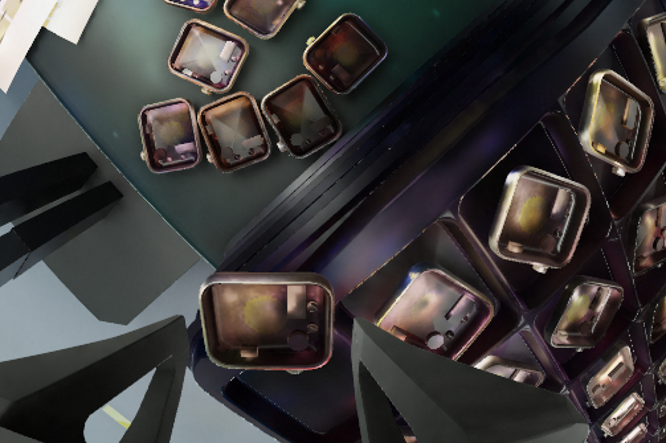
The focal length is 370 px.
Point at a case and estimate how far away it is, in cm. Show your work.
Position in the image: (299, 315)
Edge pixels: (201, 323), (333, 323)
Size in pixels = 333 − 201 = 132 px
Actual size ≈ 4.5 cm
Depth = focal length × actual size / size in pixels = 370 × 4.5 / 132 = 12.6 cm
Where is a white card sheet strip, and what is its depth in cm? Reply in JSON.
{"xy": [21, 11], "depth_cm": 19.6}
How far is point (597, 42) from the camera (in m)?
0.102
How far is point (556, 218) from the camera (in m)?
0.129
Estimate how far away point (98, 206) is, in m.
0.683
